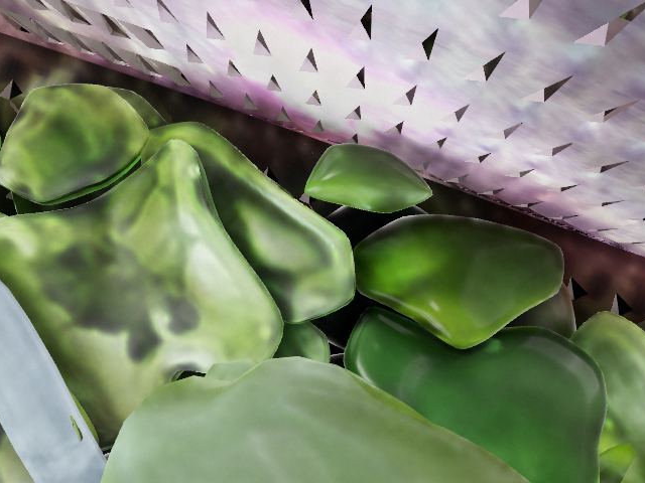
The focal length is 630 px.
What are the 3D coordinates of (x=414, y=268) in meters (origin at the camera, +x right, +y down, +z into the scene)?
(0.036, 0.011, 0.245)

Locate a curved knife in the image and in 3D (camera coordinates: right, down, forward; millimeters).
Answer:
[11, 356], at (-93, 35, 190)

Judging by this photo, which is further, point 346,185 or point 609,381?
point 609,381

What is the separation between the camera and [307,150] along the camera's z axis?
29.8cm

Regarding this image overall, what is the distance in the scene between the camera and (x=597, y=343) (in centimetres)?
26.2

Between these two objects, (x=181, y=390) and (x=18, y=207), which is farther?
(x=18, y=207)

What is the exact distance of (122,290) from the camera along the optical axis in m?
0.230

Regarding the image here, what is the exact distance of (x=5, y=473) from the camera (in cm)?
20.5

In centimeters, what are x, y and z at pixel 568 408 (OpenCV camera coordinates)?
(9.5, 6.4, 23.9)

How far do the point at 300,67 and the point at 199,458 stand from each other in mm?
156

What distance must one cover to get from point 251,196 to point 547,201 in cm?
12.0

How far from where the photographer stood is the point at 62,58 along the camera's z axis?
30.5 cm

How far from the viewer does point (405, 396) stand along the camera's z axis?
24.3cm

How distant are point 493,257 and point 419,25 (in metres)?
0.129

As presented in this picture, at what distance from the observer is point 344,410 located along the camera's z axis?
74 mm

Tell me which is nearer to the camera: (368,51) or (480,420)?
(368,51)

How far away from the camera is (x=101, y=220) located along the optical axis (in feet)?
0.775

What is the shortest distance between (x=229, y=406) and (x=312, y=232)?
0.159 m
